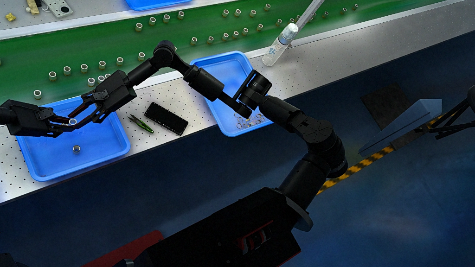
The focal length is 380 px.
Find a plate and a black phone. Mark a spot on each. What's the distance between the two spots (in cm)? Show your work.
Plate: pixel (63, 11), depth: about 153.8 cm
Black phone: pixel (165, 121), depth: about 150.1 cm
Gap in the image plane: about 60.5 cm
Depth gap = 153.8 - 150.1 = 3.7 cm
Distance = sqrt(gap in the image plane^2 + depth gap^2) = sqrt(60.5^2 + 3.7^2) = 60.6 cm
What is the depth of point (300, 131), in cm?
106.5
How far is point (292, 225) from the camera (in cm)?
98.3
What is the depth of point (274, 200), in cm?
70.7
